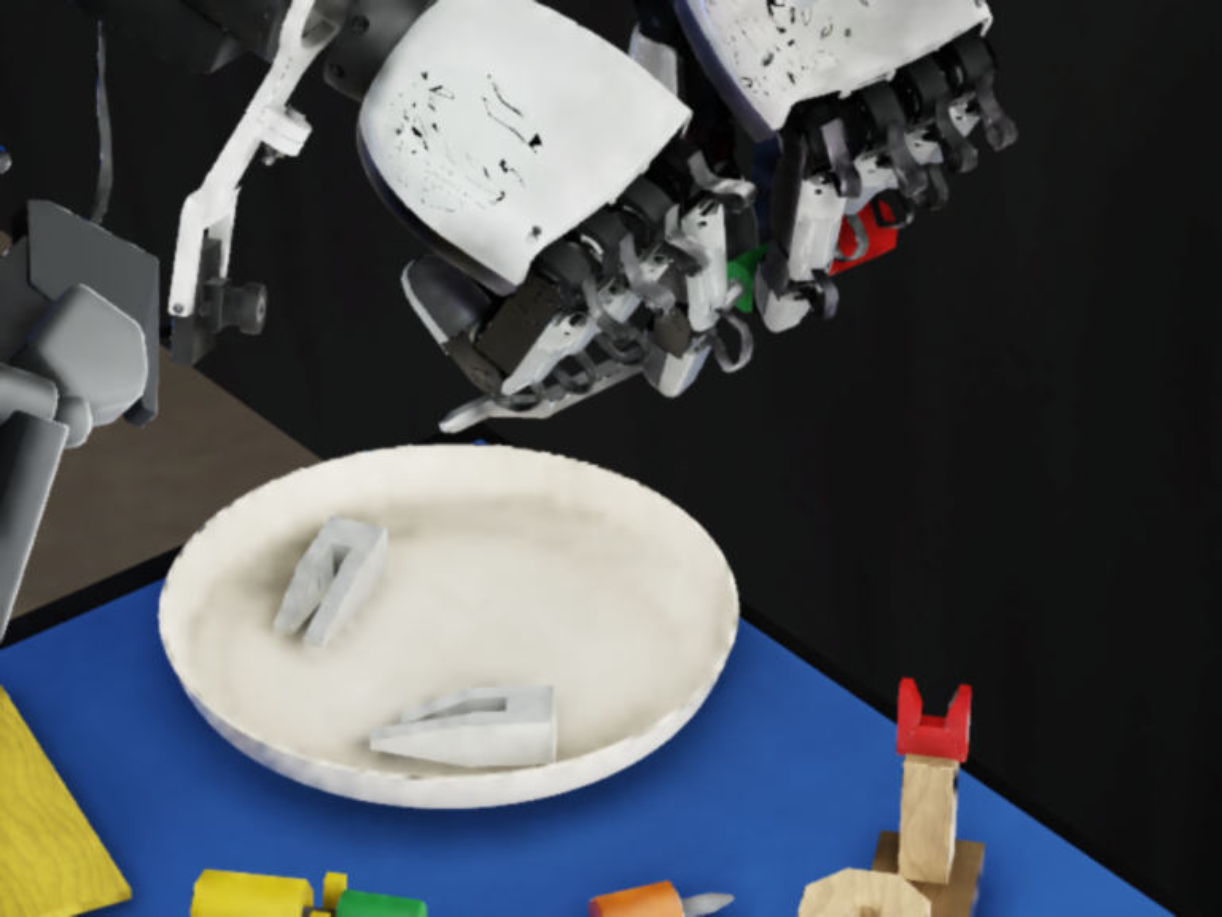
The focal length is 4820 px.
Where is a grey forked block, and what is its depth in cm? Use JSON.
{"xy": [468, 731], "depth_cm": 159.4}
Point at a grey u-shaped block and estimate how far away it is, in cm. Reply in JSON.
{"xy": [346, 578], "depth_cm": 166.3}
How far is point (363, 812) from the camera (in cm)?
158.9
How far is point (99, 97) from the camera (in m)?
1.597
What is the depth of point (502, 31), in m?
1.543
